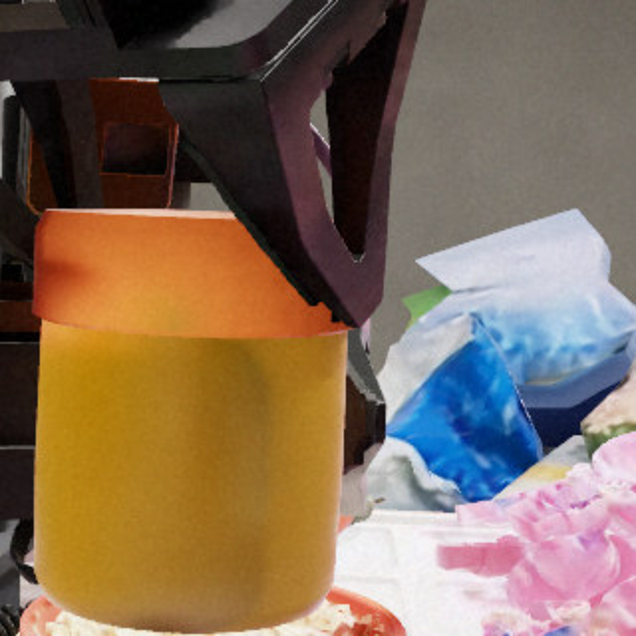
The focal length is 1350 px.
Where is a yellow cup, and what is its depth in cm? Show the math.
Location: (163, 483)
Edges: (35, 474), (341, 486)
Size in the image = sqrt((341 - 35)**2 + (486 - 474)**2) = 306 px
True size ~ 6.4 cm
Distance from the camera = focal length * true size / size in the image = 1350 * 6.4 / 306 = 28.2 cm
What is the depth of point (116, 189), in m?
0.376
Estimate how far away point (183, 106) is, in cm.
21.4
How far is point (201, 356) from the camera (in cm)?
26.1
